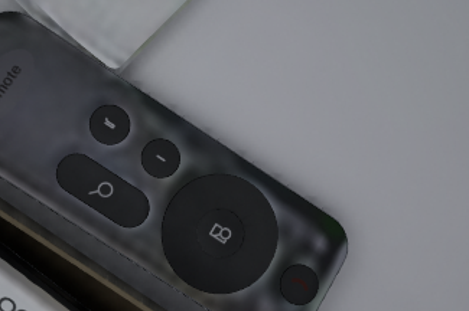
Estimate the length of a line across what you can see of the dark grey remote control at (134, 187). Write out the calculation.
Physical size ≈ 4.8 cm
Endpoints: (99, 240), (181, 116)
Size in pixels = √((181 − 99)² + (240 − 116)²) = 149 px
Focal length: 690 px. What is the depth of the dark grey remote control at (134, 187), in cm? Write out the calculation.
Distance from the camera = focal length × physical size ÷ size in pixels = 690 × 4.8 ÷ 149 = 22.2 cm
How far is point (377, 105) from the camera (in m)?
0.25
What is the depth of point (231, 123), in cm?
23.8
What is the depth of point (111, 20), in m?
0.23
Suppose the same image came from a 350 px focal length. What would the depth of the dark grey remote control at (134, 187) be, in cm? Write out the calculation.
Distance from the camera = focal length × physical size ÷ size in pixels = 350 × 4.8 ÷ 149 = 11.3 cm
